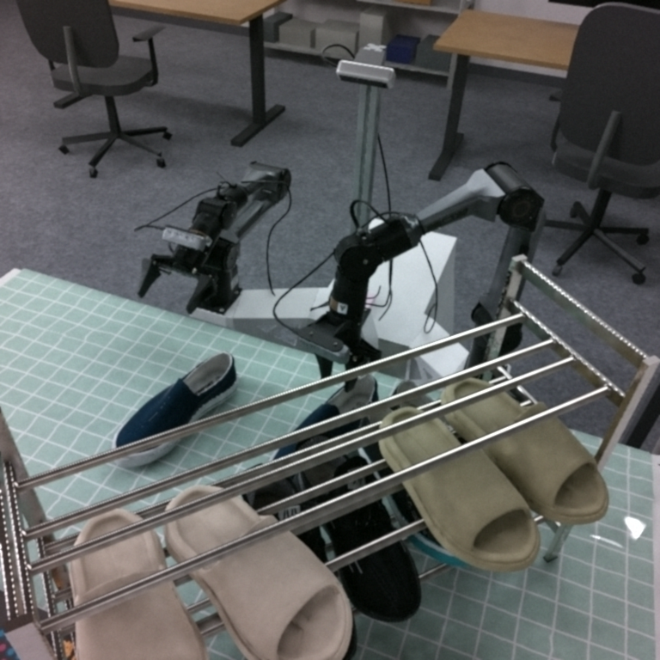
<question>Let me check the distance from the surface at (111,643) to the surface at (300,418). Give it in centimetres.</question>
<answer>59.3 cm</answer>
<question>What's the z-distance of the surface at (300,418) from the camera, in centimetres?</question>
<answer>111.1 cm</answer>
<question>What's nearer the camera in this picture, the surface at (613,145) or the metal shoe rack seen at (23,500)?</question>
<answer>the metal shoe rack seen at (23,500)</answer>
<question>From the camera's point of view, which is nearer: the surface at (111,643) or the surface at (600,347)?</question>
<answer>the surface at (111,643)</answer>
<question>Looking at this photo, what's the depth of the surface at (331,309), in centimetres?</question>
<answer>98.5 cm</answer>
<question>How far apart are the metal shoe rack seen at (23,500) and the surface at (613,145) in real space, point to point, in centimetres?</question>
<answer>249.5 cm</answer>
